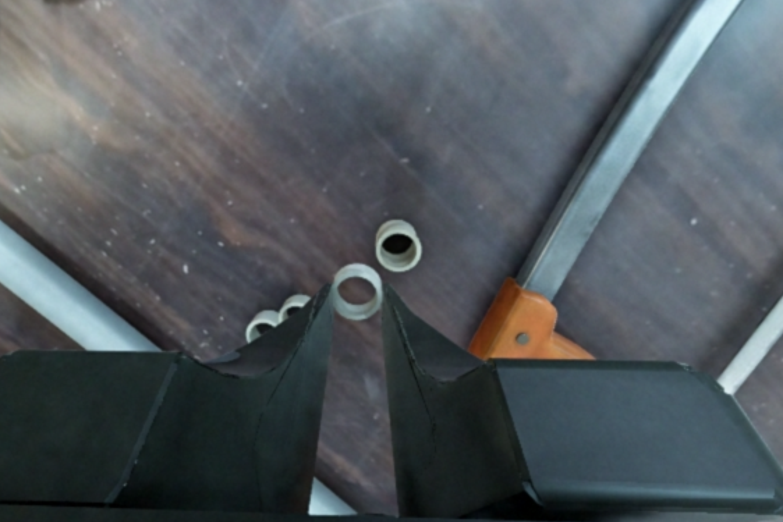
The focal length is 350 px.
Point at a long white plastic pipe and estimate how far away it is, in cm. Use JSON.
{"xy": [77, 315], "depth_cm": 18.7}
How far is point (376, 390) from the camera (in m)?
0.209
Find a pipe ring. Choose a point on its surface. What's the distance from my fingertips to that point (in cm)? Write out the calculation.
Where the fingertips would meet: pixel (356, 281), depth ≈ 14.0 cm
Pipe ring: pixel (360, 270), depth ≈ 13.9 cm
Ahead = object depth - fingertip depth = 13.9 - 14.0 = -0.1 cm
Right of the fingertips ≈ 0.2 cm
Down from the fingertips ≈ -0.4 cm
Straight-line distance = sqrt(ahead^2 + right^2 + down^2) = sqrt((-0.1)^2 + 0.2^2 + (-0.4)^2) = 0.5 cm
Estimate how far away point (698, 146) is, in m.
0.163
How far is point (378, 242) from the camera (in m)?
0.164
